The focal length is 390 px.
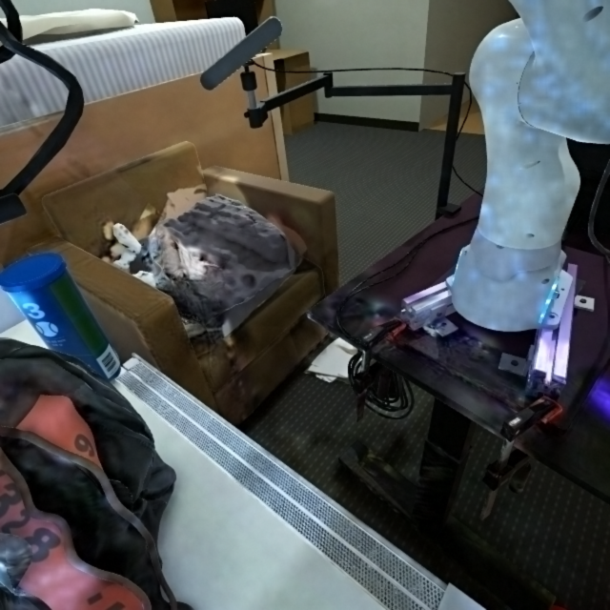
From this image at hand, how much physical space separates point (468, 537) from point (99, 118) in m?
1.709

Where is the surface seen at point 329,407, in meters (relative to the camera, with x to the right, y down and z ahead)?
(0.092, 0.389, 1.477)

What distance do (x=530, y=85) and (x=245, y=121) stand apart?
5.251 ft

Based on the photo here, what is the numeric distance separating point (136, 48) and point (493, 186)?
1.441 meters

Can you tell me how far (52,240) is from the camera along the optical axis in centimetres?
124.7

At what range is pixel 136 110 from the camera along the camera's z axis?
4.611 feet

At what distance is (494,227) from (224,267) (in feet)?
2.934

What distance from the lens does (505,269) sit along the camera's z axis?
1.804 feet

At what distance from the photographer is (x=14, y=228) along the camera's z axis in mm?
1234

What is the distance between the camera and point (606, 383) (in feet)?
1.903

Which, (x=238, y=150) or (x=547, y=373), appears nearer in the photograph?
(x=547, y=373)

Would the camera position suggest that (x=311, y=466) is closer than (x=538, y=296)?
No

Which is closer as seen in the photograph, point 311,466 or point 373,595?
point 373,595

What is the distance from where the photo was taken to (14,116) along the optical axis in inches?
46.88

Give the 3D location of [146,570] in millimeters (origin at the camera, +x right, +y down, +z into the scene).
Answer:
(-152, 254, 372)

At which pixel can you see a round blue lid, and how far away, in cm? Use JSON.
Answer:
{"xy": [25, 269], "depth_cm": 50.6}

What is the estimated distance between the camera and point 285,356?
143.1 cm

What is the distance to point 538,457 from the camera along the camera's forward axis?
1.679 feet
